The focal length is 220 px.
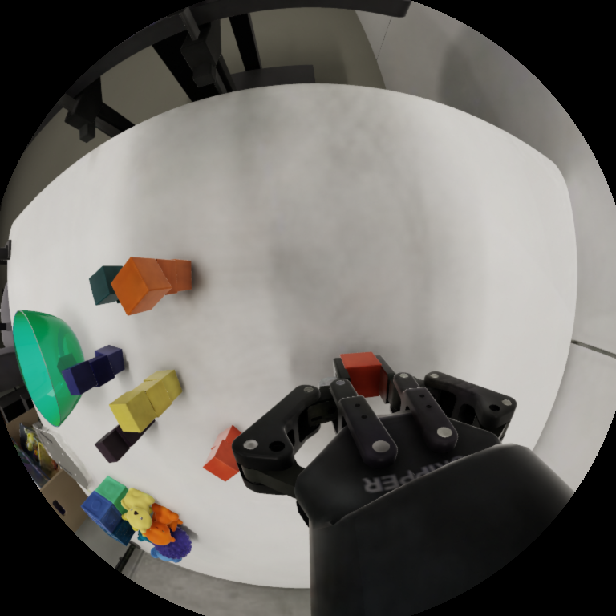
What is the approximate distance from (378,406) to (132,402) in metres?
0.214

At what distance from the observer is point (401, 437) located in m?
0.072

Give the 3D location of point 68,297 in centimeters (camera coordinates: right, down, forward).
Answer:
(-32.6, -1.4, 17.8)

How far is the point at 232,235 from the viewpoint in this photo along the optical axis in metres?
0.173

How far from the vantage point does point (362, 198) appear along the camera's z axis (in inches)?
6.65

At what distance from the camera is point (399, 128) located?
0.157 metres

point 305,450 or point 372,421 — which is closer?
point 372,421

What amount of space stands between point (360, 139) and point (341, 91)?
0.232 ft

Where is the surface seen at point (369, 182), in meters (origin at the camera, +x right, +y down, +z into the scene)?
(0.053, -0.108, 0.167)

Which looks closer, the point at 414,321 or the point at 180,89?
the point at 414,321

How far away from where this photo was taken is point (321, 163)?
164mm

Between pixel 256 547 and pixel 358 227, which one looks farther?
pixel 256 547

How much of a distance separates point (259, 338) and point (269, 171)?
144 mm

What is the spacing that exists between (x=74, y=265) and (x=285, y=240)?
0.936ft

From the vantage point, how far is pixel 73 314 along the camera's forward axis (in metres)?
0.181

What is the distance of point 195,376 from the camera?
191mm

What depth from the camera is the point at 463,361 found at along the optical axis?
7.51 inches
